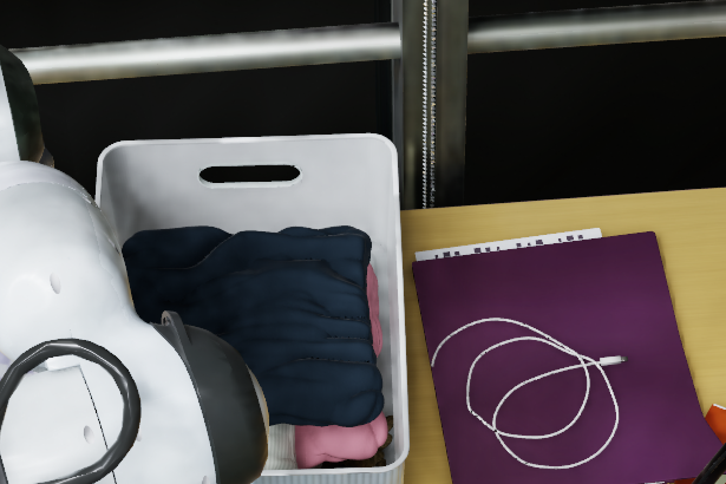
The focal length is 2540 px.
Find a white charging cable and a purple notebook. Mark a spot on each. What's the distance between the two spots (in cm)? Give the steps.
White charging cable: pixel (608, 361), depth ~ 245.6 cm
Purple notebook: pixel (660, 398), depth ~ 243.3 cm
Offset across the image ~ 5.8 cm
Depth offset = 245.6 - 243.3 = 2.3 cm
Total distance = sqrt(offset across the image**2 + depth offset**2) = sqrt(5.8**2 + 2.3**2) = 6.2 cm
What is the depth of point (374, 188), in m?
2.508
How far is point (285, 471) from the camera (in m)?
2.220
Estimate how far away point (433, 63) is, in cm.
246.6
